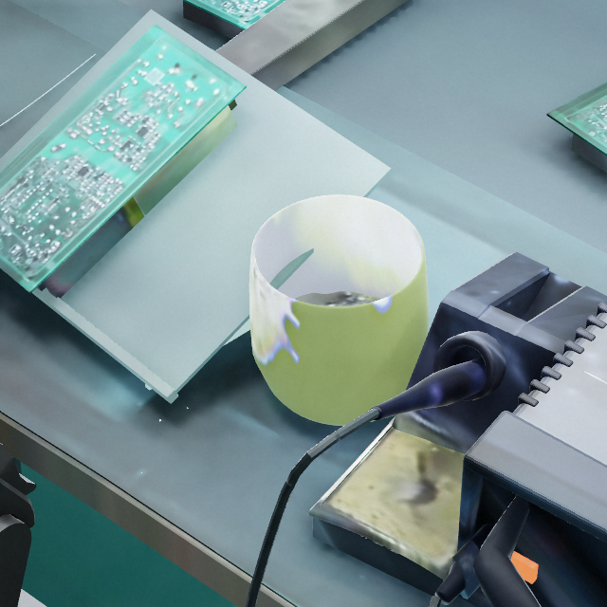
Operator: Less than 140 cm from the camera: is that where the soldering iron cord near (286, 492) is? True or false?
Robot: true
Operator: the depth at the yellow cleaning sponge near (421, 521)? Round it.
Robot: 116 cm
Operator: Does the camera see the point at (449, 575) at a greater distance than the green circuit board near (52, 214)? True or false?
Robot: false
Operator: Give an estimate of the distance between the yellow cleaning sponge near (421, 521) and the dark soldering iron near (442, 387). Round it.
Robot: 8 cm
Operator: Roughly how far is the soldering iron cord near (286, 492) from the point at (282, 59) in the actual scene? Round it.
Robot: 48 cm
Operator: Say the depth of the point at (490, 509). Round it.
Robot: 112 cm
